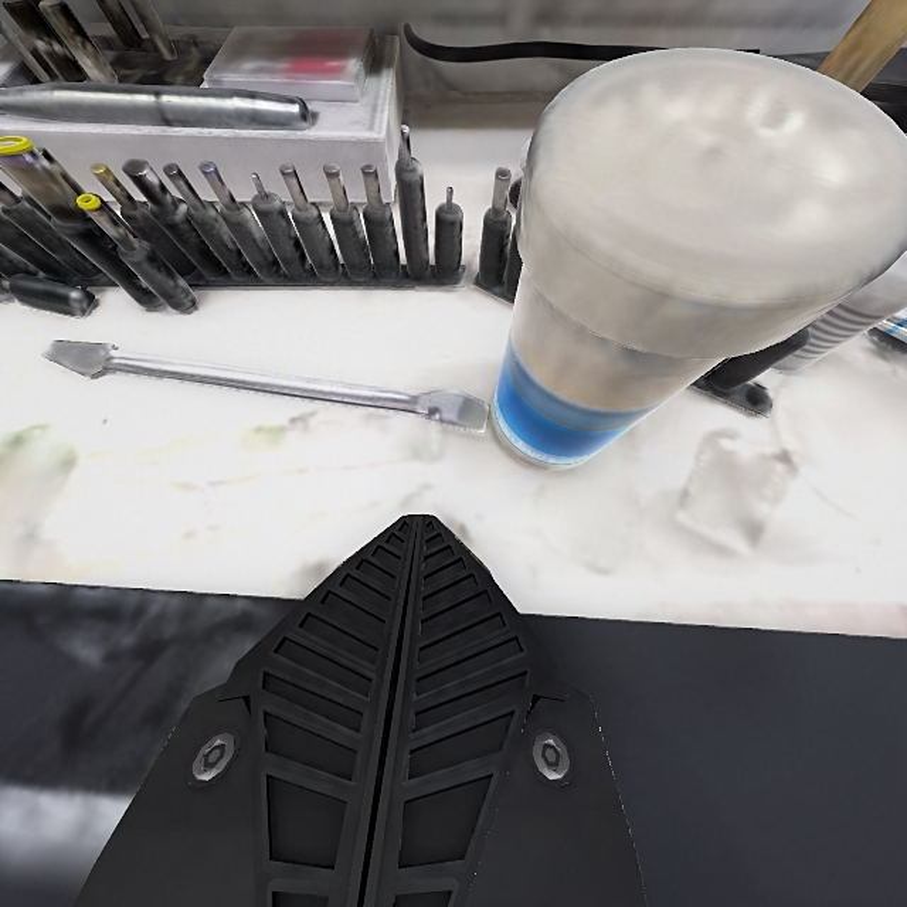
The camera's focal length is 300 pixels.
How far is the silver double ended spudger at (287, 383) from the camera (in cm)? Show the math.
Physical size ≈ 17.9 cm
Opposite edges: (44, 350), (488, 412)
Apparent size = √((488 - 44)² + (412 - 350)²) = 448 px
Distance = focal length · physical size / apparent size = 300 · 17.9 / 448 = 12.0 cm
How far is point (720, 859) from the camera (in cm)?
7.0
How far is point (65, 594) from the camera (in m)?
0.088
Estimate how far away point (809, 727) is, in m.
0.078
